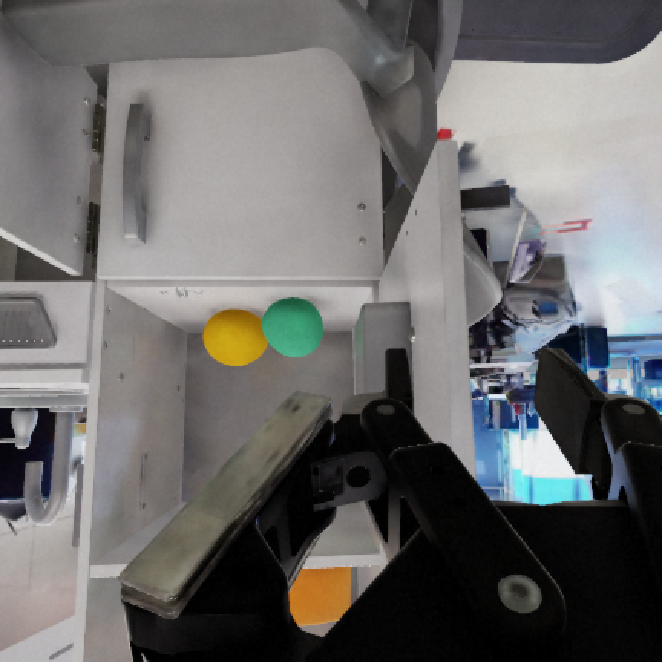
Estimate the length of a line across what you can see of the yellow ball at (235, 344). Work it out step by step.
Actual span ~ 6.3 cm
Endpoints: (235, 308), (235, 366)
Apparent span = 366 - 308 = 58 px
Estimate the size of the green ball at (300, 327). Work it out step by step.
Actual span ~ 5.9 cm
Endpoints: (262, 327), (323, 327)
Apparent span = 323 - 262 = 61 px
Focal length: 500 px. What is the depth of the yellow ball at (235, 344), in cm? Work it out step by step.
Depth = focal length * actual span / apparent span = 500 * 6.3 / 58 = 54.3 cm
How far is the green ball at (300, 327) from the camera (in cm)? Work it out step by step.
Depth = focal length * actual span / apparent span = 500 * 5.9 / 61 = 48.4 cm
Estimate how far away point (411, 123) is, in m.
0.436
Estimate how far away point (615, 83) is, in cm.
141.4
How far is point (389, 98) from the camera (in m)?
0.407
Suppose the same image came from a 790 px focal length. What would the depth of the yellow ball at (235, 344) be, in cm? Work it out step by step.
Depth = focal length * actual span / apparent span = 790 * 6.3 / 58 = 85.8 cm
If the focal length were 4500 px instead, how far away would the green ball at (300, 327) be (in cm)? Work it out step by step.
Depth = focal length * actual span / apparent span = 4500 * 5.9 / 61 = 435.2 cm
